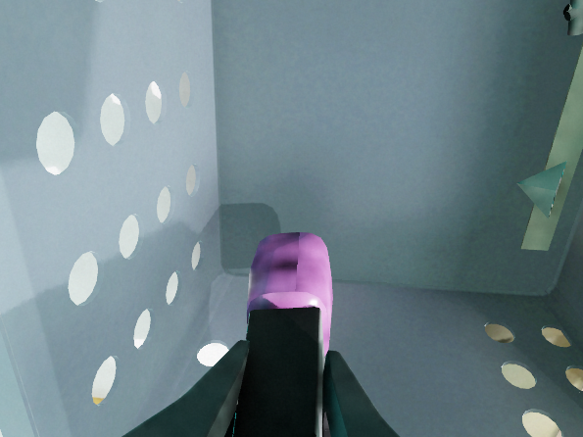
Q1. How far does the purple nail polish bottle located at (x=293, y=270) lie from the point of view of this shot? No need to be exact.
A1. 5 inches

Q2. Need to know the nearer one: the crossing grey cylinders located at (x=580, y=13) or the point at (x=539, y=213).
A2. the crossing grey cylinders located at (x=580, y=13)

Q3. What's the additional depth of the point at (x=273, y=285) compared with the point at (x=91, y=135)? No need to be exact.
A3. 1 inch

Q4. Which one is closer to the lens, the point at (x=284, y=420) or the point at (x=290, y=260), in this image?
A4. the point at (x=284, y=420)

